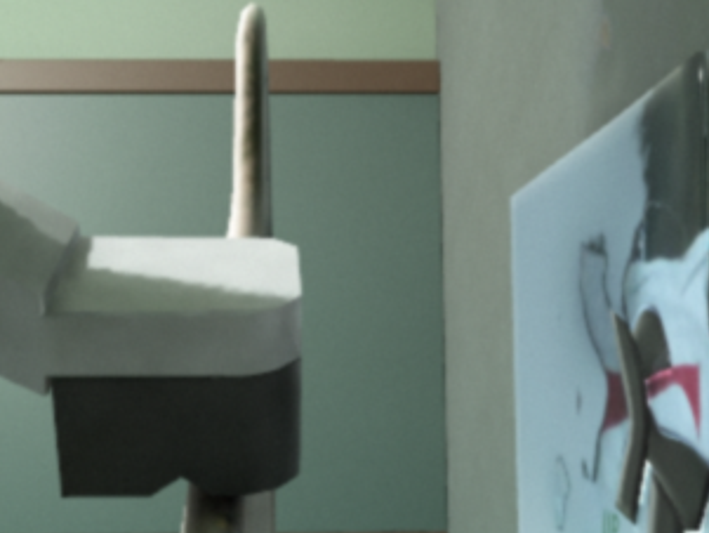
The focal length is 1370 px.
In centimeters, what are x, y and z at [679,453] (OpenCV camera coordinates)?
(25.6, 14.8, 107.8)

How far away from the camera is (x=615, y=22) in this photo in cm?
135.3

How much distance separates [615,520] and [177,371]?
4.091 ft

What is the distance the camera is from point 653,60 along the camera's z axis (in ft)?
3.991

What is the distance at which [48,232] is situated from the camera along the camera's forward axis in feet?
0.344

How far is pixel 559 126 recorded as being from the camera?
1629 millimetres

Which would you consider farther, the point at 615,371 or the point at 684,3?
the point at 615,371

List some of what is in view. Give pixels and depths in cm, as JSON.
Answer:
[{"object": "dark scrap", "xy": [632, 498], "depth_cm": 121.9}, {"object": "white printed sack", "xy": [648, 182], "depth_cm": 117.1}]

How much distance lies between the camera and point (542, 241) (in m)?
1.641

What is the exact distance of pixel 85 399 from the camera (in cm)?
9.6

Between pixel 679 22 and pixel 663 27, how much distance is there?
0.049 m

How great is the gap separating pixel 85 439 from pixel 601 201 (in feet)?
4.180

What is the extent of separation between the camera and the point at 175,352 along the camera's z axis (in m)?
0.096

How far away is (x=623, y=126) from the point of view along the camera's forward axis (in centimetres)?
125.9

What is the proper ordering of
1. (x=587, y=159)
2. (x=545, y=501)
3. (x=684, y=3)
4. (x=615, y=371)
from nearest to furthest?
(x=684, y=3) → (x=615, y=371) → (x=587, y=159) → (x=545, y=501)

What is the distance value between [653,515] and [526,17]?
88.5cm

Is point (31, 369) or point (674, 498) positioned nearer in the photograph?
point (31, 369)

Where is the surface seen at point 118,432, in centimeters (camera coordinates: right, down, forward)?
(-1.7, 1.2, 9.7)
